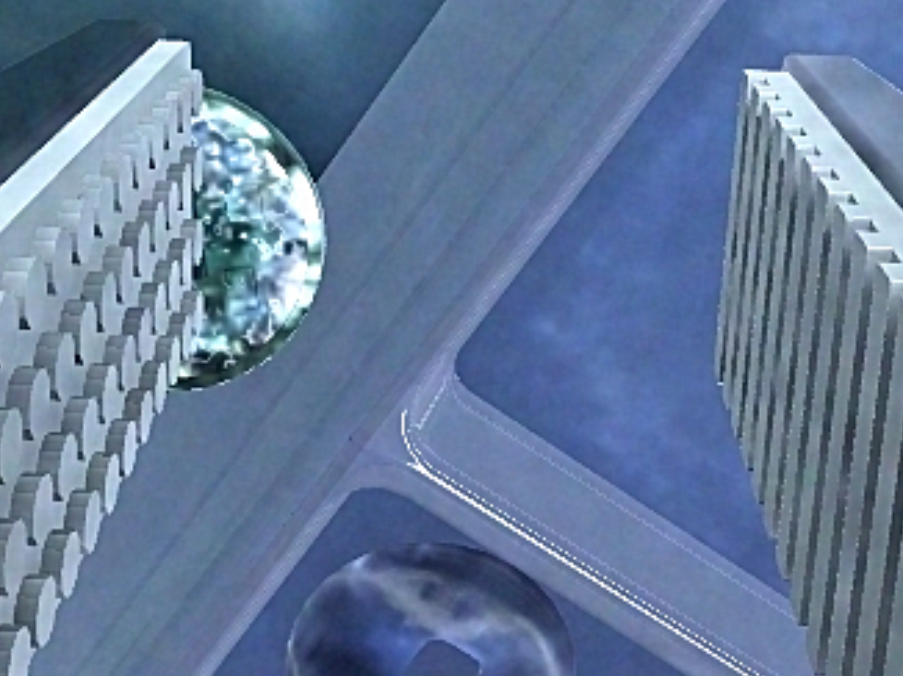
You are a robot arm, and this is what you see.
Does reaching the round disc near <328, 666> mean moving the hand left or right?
Left
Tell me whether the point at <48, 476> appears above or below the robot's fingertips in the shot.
Below
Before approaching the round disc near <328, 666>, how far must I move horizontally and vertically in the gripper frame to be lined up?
Left: 14 mm; down: 55 mm
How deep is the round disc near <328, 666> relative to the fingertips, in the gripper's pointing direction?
About 28 mm
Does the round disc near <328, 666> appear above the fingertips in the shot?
No
